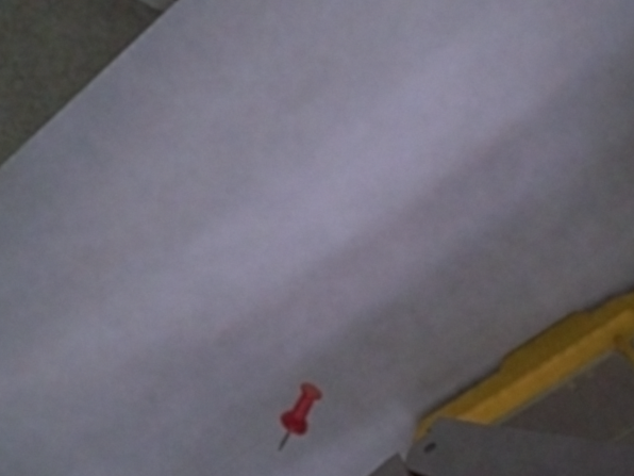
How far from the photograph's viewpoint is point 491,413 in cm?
31.2

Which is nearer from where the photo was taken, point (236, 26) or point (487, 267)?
point (236, 26)

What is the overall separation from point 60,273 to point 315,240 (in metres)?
0.142

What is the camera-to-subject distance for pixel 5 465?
0.349 meters

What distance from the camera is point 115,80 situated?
0.801 feet

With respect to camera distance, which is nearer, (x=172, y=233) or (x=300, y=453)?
(x=172, y=233)

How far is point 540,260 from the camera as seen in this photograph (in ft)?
0.968

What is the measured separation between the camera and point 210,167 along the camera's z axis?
26.5cm

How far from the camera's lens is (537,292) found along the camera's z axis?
12.00 inches

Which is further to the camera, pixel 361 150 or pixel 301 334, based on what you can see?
pixel 301 334

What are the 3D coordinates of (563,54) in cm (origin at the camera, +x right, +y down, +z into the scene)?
(12.5, -9.3, 24.3)

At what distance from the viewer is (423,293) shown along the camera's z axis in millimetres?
303

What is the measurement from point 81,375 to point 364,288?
0.582 feet

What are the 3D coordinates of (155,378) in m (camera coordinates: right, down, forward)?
(-0.097, 0.083, 0.323)

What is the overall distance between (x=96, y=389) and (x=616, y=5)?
359mm

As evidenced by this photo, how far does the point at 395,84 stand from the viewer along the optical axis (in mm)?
248

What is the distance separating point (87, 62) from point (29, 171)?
31.72 inches

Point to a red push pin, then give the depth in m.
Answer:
(290,417), 0.161 m
